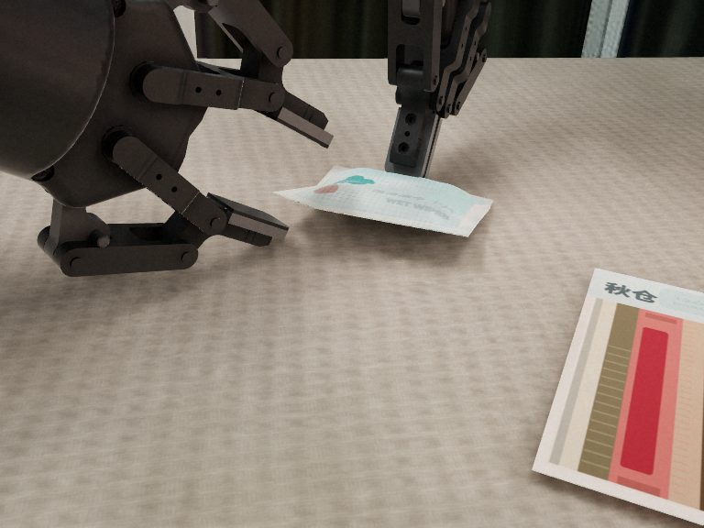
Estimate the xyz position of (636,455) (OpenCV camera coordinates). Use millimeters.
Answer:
(93, 62, 239)

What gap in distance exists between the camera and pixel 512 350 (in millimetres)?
293

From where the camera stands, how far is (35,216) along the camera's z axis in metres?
0.379

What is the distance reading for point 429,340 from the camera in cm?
29.7

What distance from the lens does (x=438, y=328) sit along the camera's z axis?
30.5cm

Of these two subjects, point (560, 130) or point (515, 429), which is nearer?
point (515, 429)

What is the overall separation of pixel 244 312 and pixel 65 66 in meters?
0.126

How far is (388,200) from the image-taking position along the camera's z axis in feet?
1.159

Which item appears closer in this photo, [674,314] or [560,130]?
[674,314]

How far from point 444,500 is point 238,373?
0.303ft

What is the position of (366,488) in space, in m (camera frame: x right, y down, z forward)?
(0.004, 0.070, 0.229)

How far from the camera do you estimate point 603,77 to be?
25.17 inches

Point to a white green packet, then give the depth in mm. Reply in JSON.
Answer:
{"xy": [386, 189], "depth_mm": 369}

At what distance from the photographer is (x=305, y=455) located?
240 millimetres

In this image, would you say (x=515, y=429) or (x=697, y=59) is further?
(x=697, y=59)

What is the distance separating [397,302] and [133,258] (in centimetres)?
11.3

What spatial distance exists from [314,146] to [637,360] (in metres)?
0.262

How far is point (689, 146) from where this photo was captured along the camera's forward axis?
0.500 metres
